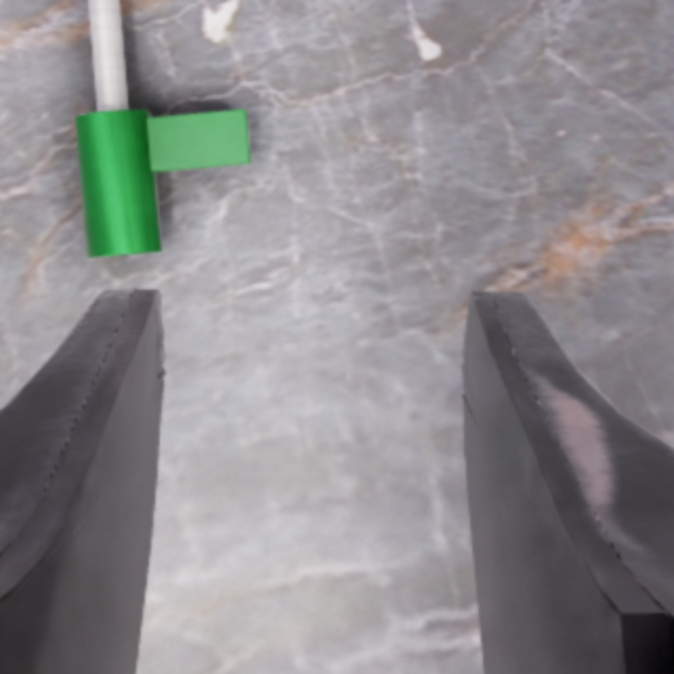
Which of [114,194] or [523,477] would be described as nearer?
[523,477]

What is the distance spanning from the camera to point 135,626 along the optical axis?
0.14m

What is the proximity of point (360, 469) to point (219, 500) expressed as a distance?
0.03 metres

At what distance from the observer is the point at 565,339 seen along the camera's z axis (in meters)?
0.32

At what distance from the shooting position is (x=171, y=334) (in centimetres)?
32.7

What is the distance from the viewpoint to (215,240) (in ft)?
1.06

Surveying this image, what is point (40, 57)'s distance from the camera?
1.057ft

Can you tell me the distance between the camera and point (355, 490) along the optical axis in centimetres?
32.9

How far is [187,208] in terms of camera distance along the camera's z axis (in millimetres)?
324

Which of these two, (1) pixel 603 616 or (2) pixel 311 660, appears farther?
(2) pixel 311 660

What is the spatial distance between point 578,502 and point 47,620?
0.04 m

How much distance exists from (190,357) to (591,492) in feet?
0.78

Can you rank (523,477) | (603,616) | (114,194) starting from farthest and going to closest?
(114,194) > (523,477) > (603,616)

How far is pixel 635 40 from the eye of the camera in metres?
0.32

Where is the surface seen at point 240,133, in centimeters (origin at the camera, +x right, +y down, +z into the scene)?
(-2.1, -4.5, 31.0)

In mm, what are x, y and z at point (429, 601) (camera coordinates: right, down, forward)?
(21, 60, 331)

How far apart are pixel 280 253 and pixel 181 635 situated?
0.09 metres
